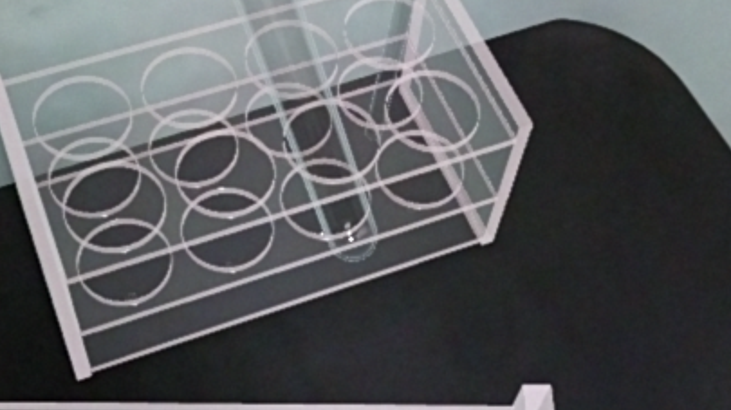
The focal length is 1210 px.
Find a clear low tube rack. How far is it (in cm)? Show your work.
Location: (114, 273)
Edges: (30, 228), (505, 79)
Span in pixels = sqrt((505 - 30)^2 + (228 - 79)^2) = 498 px
True span ≈ 15.6 cm
Distance from the camera = focal length * true span / span in pixels = 1210 * 15.6 / 498 = 37.9 cm
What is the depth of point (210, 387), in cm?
40.6
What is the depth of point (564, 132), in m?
0.472
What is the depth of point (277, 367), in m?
0.411
